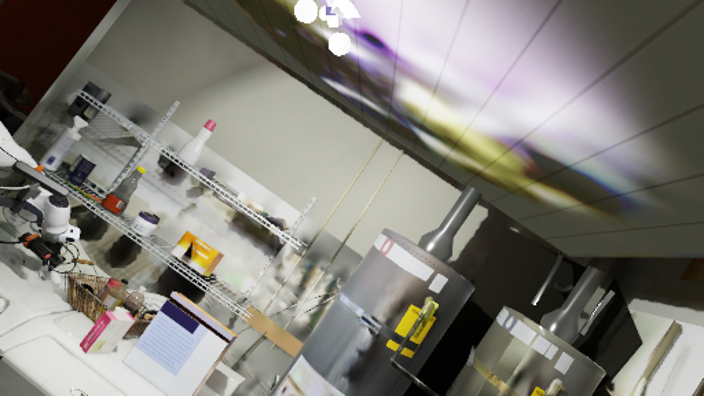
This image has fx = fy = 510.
the wicker basket @ <73, 281> depth	6.4 ft
the white spray bottle @ <65, 142> range from camera	7.5 ft
the large rectangular box @ <184, 344> distance from viewpoint	6.0 ft
sensor-to-dark grey bottle @ <116, 198> distance	7.5 ft
camera-to-orange box @ <202, 261> distance	7.4 ft
